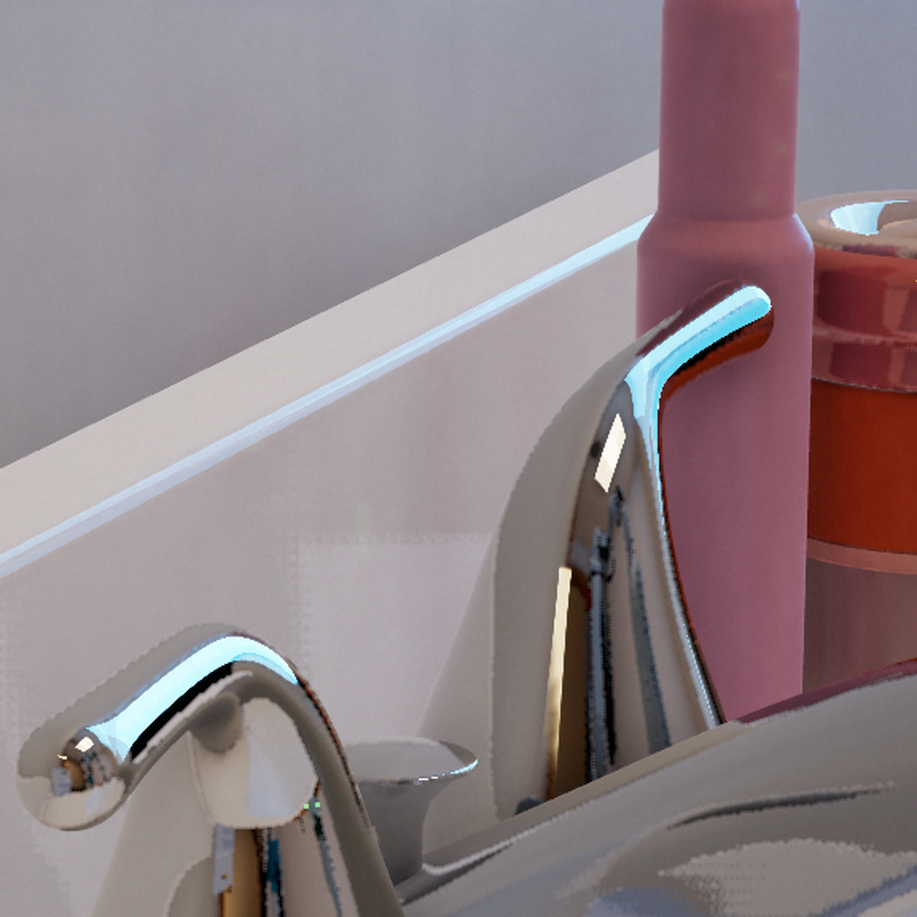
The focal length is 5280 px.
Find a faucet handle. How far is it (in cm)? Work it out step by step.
Location: (255, 844)
Edge pixels: (100, 888), (340, 742)
Span in the image = √((340 - 100)² + (888 - 742)²) = 281 px
Physical span ≈ 2.6 cm
Depth = focal length × physical span / span in the image = 5280 × 2.6 / 281 = 48.9 cm
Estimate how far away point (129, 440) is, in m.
0.609
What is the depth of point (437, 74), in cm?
76.1
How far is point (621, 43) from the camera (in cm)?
84.5
